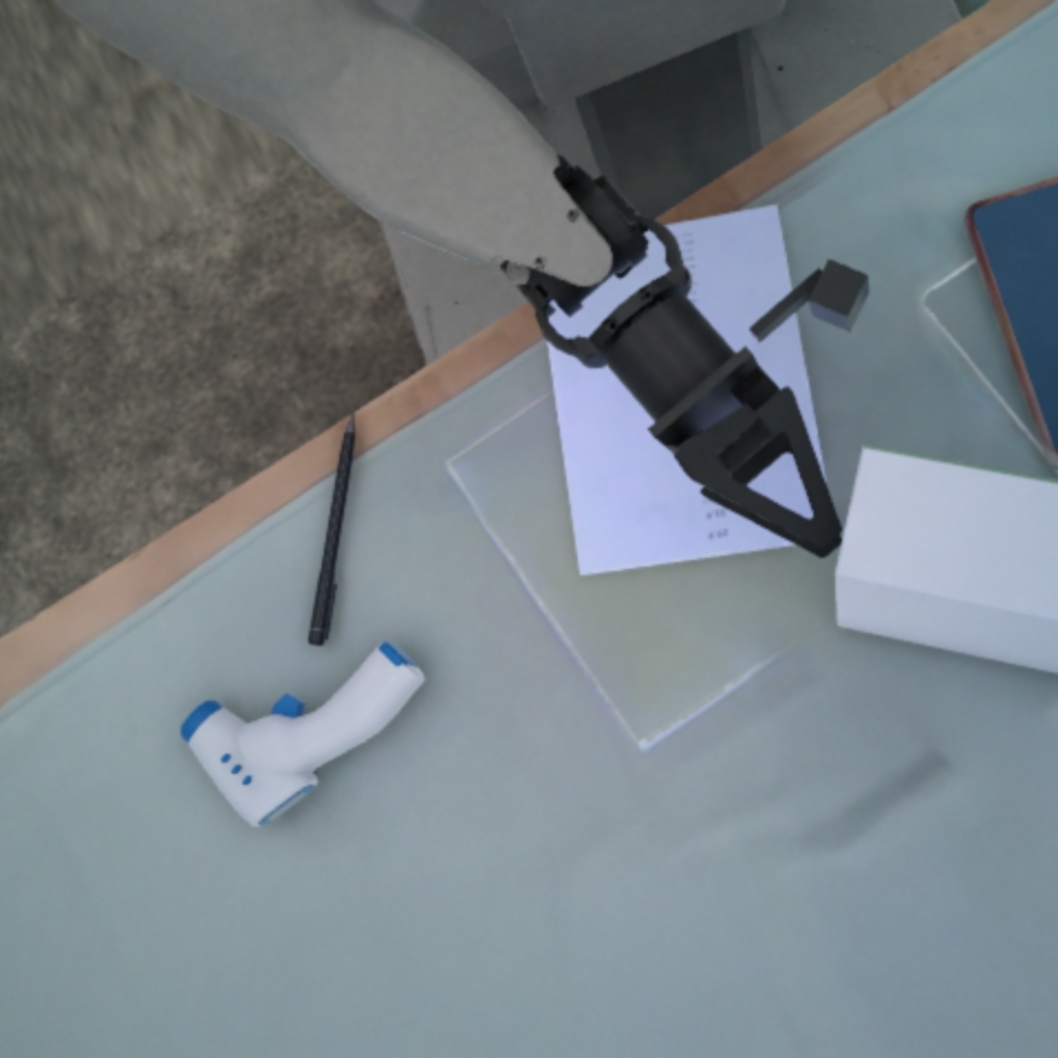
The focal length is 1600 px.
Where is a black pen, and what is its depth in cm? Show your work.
Pixel: (318, 622)
Endpoints: (317, 645), (354, 418)
Apparent size = sqrt((354 - 317)^2 + (645 - 418)^2) = 230 px
True size: about 14.7 cm
Distance = focal length * true size / apparent size = 1600 * 14.7 / 230 = 102.3 cm
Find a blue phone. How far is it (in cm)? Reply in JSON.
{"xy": [1045, 325], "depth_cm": 93.3}
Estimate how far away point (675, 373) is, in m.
0.846
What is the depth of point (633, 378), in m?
0.861
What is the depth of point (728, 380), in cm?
82.6
